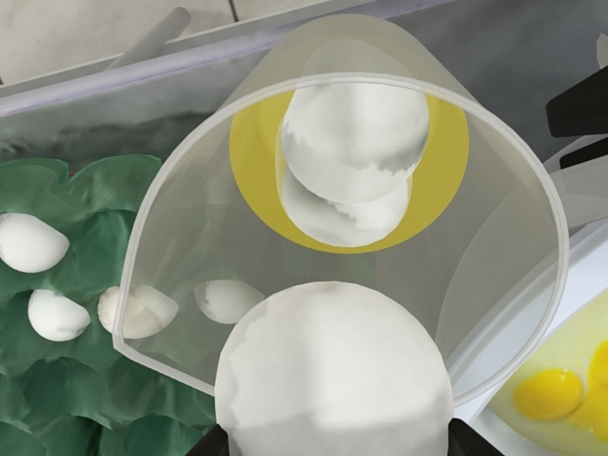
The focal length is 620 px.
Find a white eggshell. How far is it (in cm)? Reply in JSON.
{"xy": [338, 444], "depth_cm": 9.1}
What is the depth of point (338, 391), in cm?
9.3
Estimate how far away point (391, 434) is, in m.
0.092
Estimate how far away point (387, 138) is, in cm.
15.3
